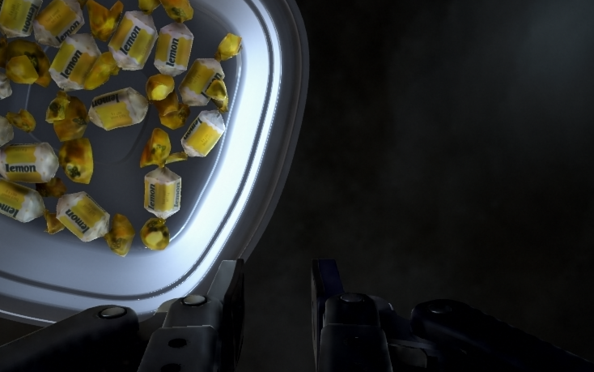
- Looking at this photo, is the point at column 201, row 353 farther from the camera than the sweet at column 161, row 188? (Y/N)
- N.
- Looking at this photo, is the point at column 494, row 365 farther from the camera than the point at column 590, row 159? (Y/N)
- N.
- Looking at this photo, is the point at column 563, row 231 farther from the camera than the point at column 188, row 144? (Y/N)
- Y.
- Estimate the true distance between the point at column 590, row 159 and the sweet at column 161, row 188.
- Roughly 24 cm.
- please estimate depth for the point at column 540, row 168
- Roughly 31 cm.
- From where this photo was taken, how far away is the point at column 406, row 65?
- Roughly 28 cm.
